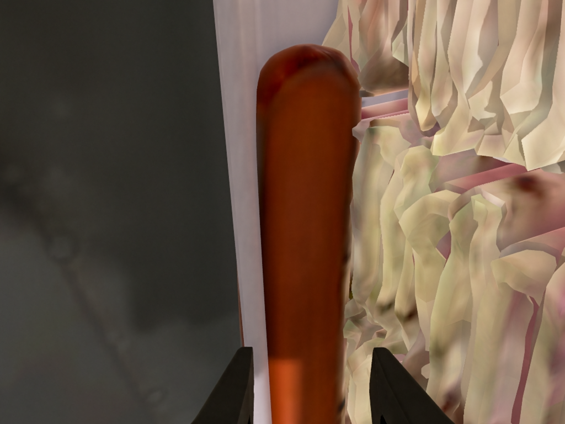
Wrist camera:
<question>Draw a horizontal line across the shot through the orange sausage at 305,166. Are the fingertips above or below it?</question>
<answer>below</answer>
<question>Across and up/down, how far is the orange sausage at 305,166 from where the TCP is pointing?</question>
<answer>0.1 in left / 1.5 in up</answer>
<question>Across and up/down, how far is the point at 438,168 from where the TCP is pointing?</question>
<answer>1.0 in right / 1.8 in up</answer>
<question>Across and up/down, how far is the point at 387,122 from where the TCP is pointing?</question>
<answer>0.7 in right / 1.9 in up</answer>
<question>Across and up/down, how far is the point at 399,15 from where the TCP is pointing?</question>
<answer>0.8 in right / 2.8 in up</answer>
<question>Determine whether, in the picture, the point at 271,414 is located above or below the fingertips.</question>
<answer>below</answer>
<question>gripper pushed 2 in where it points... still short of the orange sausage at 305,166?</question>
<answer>no</answer>
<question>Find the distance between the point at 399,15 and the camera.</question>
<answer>5.3 in</answer>
